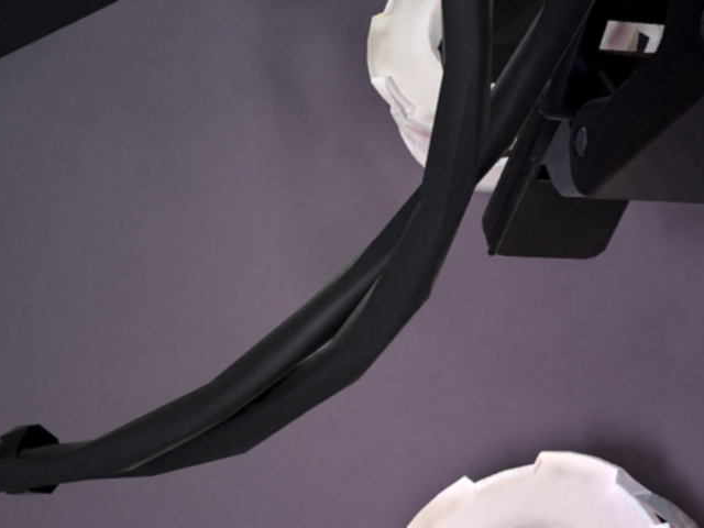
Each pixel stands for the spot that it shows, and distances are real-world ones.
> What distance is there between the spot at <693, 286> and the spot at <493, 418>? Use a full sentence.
The spot at <693, 286> and the spot at <493, 418> are 0.046 meters apart.
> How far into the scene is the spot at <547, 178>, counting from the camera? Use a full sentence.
The spot at <547, 178> lies at roughly 0.415 meters from the camera.
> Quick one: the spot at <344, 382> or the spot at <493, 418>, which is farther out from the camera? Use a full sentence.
Comparing how far the spot at <493, 418> and the spot at <344, 382> are from the camera, the farther is the spot at <493, 418>.
